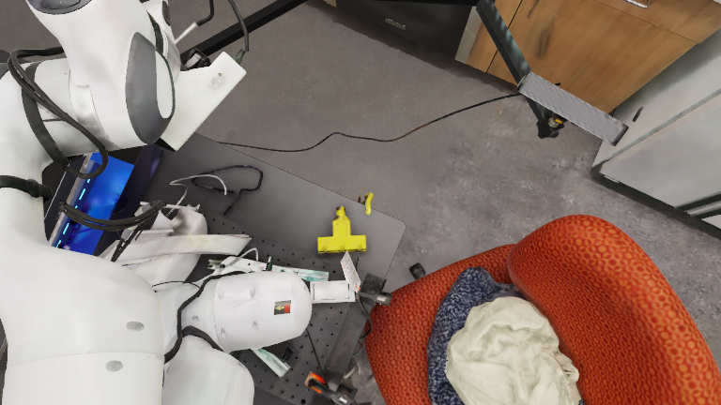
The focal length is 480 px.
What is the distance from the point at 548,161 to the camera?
6.224ft

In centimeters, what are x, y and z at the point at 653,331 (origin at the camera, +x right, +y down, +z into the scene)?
(53.0, 23.3, 86.9)

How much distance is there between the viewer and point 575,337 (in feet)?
3.57

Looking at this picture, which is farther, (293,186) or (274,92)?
(274,92)

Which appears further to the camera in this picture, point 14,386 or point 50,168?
point 50,168

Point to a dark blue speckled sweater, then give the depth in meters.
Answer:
[473, 284], 1.262 meters

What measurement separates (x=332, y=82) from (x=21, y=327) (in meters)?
1.75

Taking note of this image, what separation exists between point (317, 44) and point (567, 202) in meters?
1.20

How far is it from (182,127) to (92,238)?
0.59m

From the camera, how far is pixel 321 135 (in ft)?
6.38

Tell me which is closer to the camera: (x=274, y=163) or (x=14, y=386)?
(x=14, y=386)

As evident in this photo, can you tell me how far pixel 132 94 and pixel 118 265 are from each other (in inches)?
6.48

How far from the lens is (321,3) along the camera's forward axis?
6.767ft

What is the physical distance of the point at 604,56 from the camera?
4.773 ft

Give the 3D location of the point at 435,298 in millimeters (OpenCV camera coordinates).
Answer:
(202, 261, 1305)

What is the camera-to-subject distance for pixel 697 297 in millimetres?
1779

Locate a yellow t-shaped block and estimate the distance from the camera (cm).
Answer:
[348, 242], 107.1 cm

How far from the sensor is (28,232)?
422 mm

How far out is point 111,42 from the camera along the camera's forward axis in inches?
17.63
